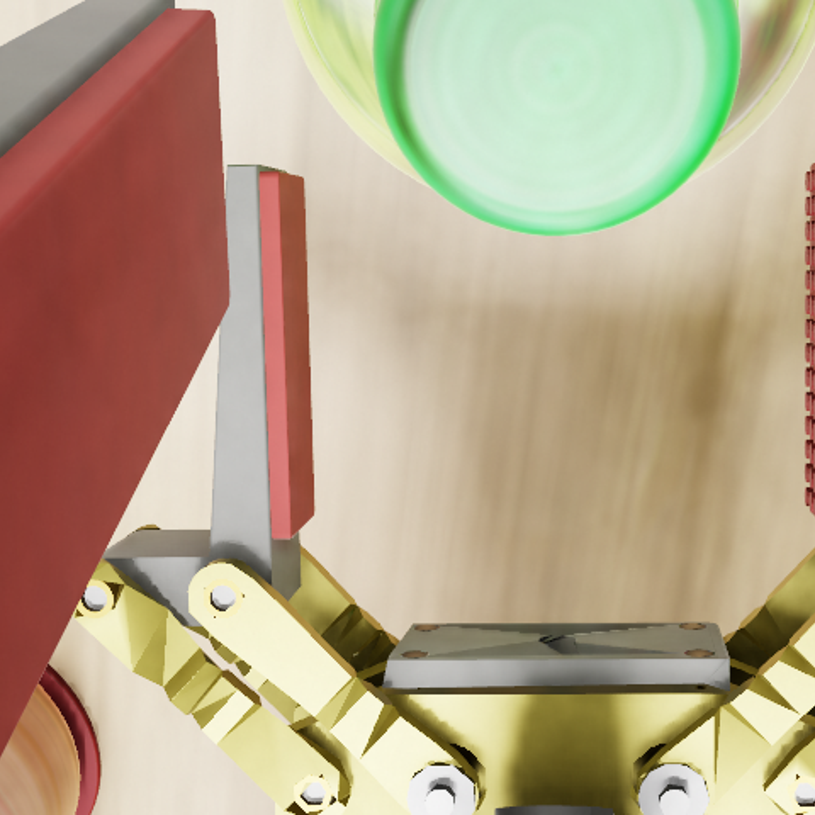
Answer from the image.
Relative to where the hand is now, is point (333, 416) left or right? left
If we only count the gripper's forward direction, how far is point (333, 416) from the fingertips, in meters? 0.22 m
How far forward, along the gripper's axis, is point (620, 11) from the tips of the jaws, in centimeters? 2 cm
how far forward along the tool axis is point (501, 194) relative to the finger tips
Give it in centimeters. 2 cm
